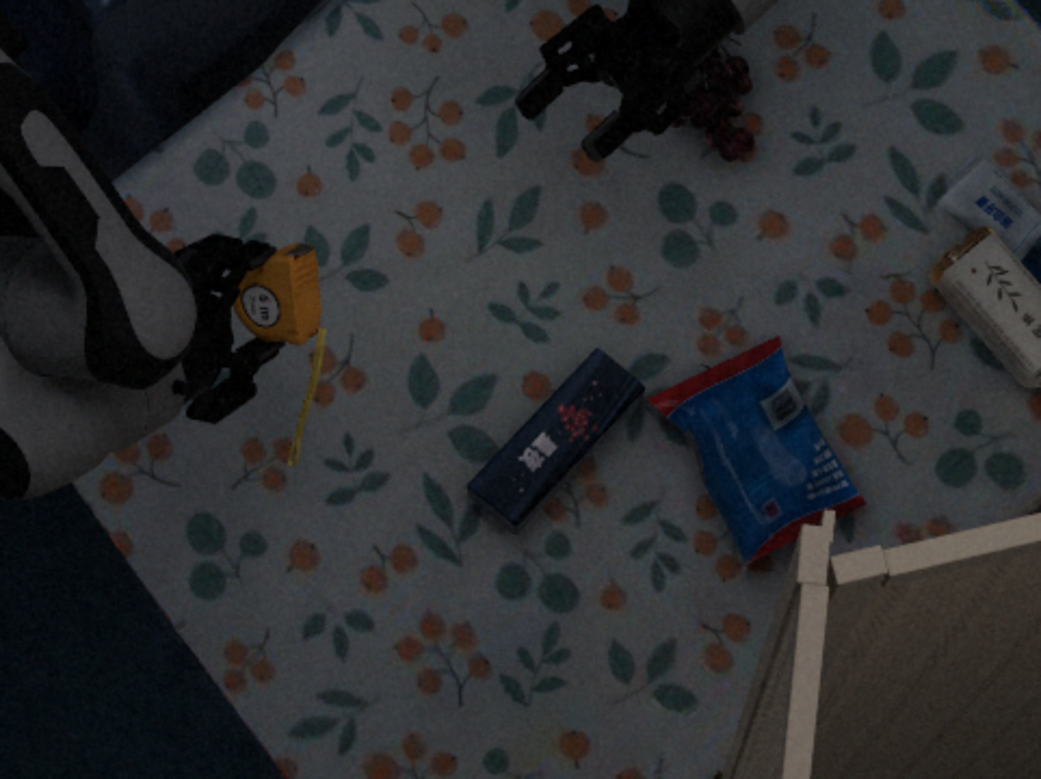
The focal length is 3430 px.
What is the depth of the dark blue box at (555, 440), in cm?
283.8
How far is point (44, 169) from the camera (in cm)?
228.5
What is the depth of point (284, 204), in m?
2.900
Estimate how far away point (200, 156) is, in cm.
290.7
